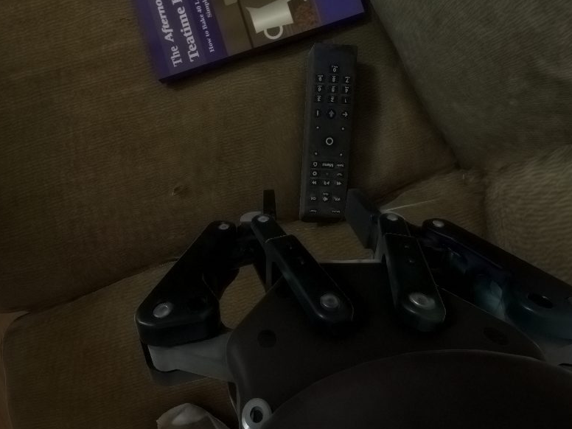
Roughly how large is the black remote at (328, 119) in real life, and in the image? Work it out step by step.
Physical size ≈ 17.8 cm
Edges: (322, 223), (333, 44)
Apparent size = sqrt((333 - 322)^2 + (223 - 44)^2) = 179 px
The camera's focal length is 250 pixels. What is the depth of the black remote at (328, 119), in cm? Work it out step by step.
Distance from the camera = focal length * physical size / apparent size = 250 * 17.8 / 179 = 24.9 cm
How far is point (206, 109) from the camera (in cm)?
27.5
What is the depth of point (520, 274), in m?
0.084
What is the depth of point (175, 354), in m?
0.072
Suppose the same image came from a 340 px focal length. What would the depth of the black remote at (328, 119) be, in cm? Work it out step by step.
Distance from the camera = focal length * physical size / apparent size = 340 * 17.8 / 179 = 33.8 cm
